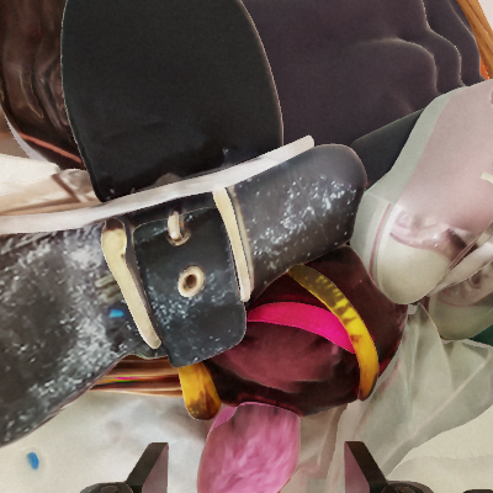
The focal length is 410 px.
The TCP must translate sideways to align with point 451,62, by 7 inches right.
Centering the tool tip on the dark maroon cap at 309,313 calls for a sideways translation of 1 inch right.
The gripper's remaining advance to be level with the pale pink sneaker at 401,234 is 1 inch.
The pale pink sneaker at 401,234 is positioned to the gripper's right.
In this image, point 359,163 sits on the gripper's right.
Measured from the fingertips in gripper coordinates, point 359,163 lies 2 inches right, 5 inches up and 2 inches forward.
